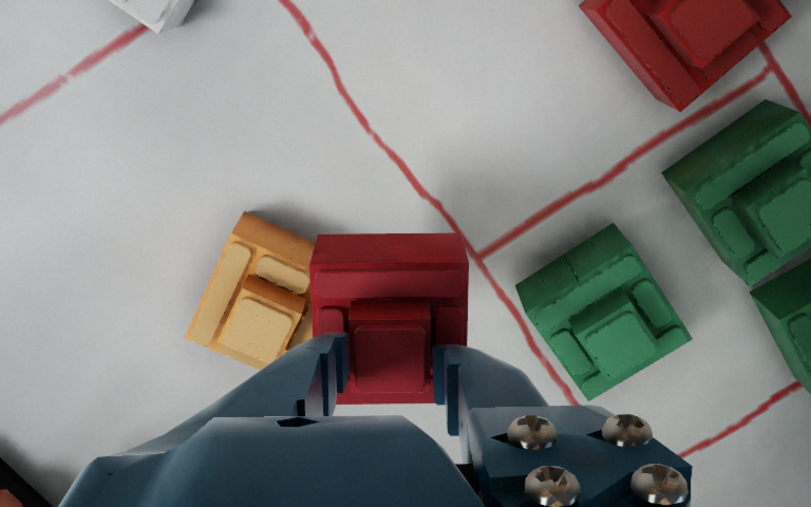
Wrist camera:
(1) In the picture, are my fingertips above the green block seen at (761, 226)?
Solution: no
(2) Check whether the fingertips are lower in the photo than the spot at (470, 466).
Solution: no
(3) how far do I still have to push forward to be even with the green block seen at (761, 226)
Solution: 3.6 cm
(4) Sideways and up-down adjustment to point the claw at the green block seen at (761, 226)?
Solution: 8.1 cm to the right, 1.4 cm up
